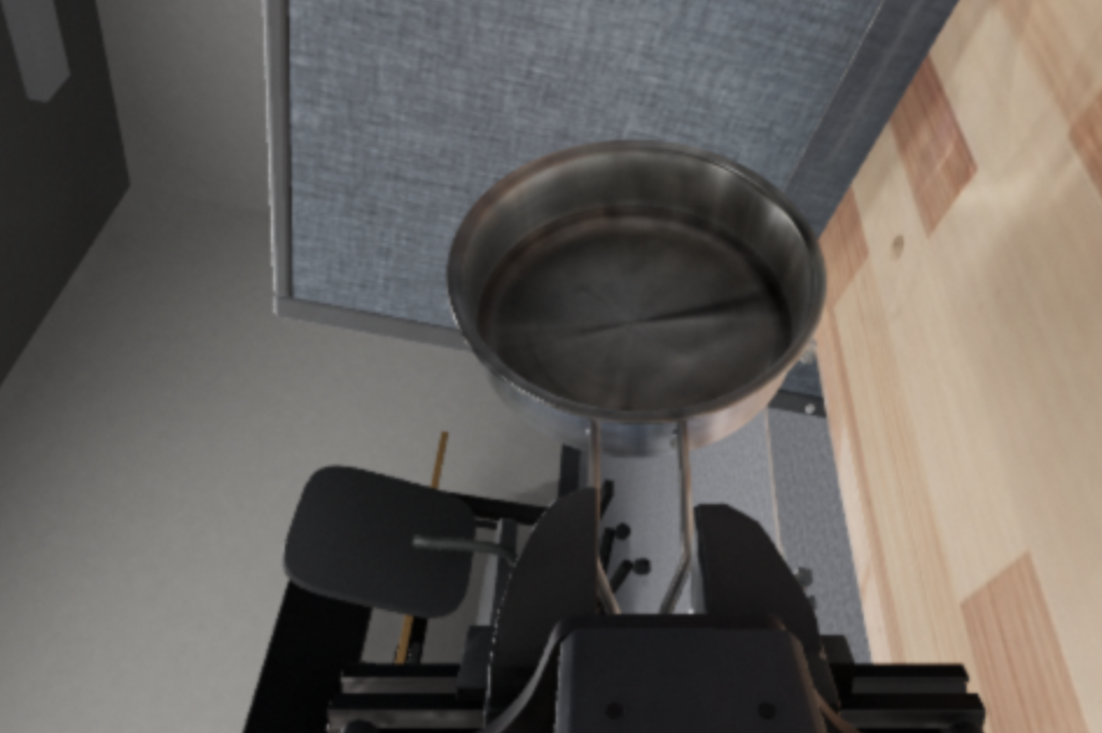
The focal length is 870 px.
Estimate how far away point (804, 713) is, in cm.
8.6
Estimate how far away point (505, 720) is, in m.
0.105
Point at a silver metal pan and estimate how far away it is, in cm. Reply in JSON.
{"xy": [720, 281], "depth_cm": 25.5}
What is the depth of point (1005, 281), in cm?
23.0
